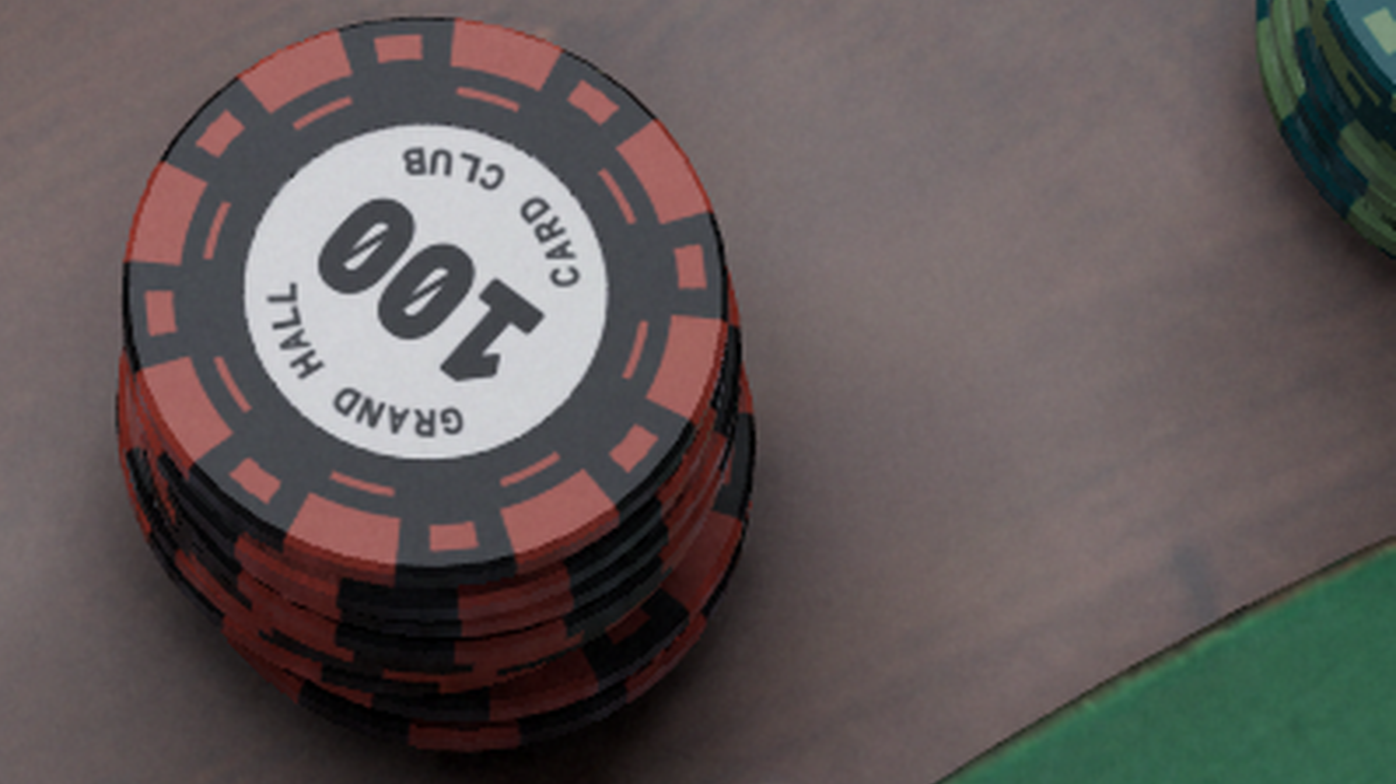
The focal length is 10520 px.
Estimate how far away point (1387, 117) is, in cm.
70.5
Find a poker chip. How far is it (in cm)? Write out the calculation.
Position in the image: (509, 376)
Edge pixels: (122, 302), (727, 302)
Span in the image = 727 − 122 = 605 px
Real span ≈ 4.0 cm
Depth = focal length × real span / span in the image = 10520 × 4.0 / 605 = 69.6 cm
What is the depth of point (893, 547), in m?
0.719
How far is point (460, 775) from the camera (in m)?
0.713
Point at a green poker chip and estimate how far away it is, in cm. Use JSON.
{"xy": [1338, 194], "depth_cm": 72.1}
